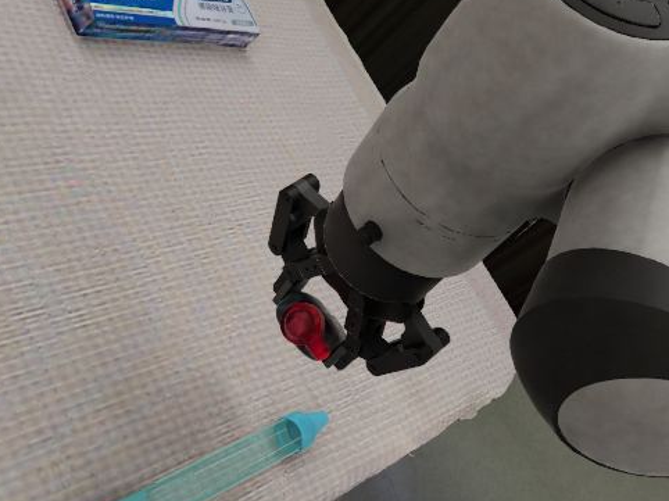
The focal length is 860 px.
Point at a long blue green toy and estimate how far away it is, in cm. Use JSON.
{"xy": [228, 464], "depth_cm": 62.4}
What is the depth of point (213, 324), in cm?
73.4
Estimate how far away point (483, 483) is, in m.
2.011
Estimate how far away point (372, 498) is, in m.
1.755
